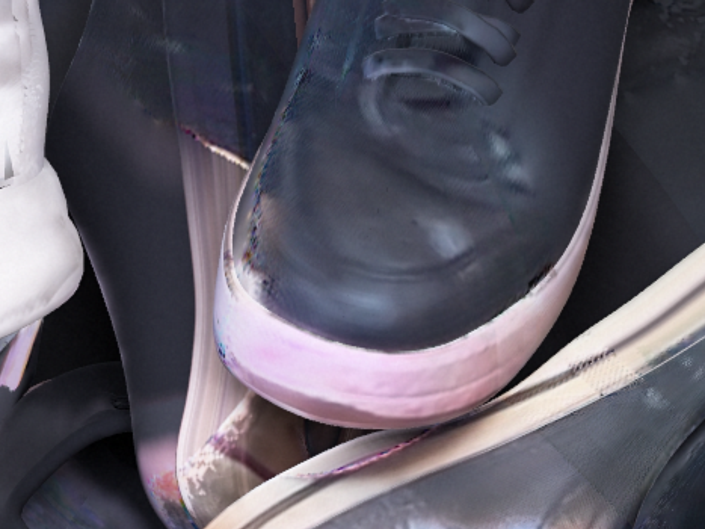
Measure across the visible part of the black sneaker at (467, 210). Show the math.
True size ~ 10.0 cm
Opposite edges: (246, 173), (591, 231)
Size in the image = sqrt((591 - 246)**2 + (231 - 173)**2) = 350 px
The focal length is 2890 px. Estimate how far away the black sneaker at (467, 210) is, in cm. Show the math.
Distance = focal length * true size / size in the image = 2890 * 10.0 / 350 = 82.6 cm
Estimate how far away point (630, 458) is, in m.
0.78
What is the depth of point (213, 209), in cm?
85.7
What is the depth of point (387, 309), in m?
0.77
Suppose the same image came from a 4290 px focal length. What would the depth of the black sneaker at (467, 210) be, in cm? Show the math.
Distance = focal length * true size / size in the image = 4290 * 10.0 / 350 = 122.6 cm
